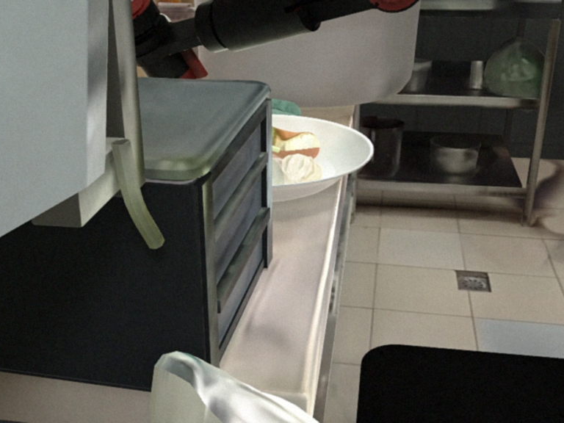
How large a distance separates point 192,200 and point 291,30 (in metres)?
0.30

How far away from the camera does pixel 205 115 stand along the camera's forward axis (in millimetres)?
513

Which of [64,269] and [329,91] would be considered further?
[329,91]

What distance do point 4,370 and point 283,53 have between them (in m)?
0.72

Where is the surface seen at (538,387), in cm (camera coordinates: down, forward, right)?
(33.4, 135.4, 48.7)

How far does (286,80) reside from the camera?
1.12 metres

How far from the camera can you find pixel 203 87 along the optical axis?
594mm

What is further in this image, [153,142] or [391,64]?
[391,64]

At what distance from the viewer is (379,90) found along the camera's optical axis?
1.16m

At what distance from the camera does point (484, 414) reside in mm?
1283

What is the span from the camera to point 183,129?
0.48m

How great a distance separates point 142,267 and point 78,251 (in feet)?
0.14

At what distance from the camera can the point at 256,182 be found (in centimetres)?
60.8

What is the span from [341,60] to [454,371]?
66.9 cm

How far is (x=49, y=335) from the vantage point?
0.49 m

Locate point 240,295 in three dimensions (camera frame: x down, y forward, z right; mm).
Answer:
(69, 585, -34)

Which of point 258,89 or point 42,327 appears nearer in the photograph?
point 42,327
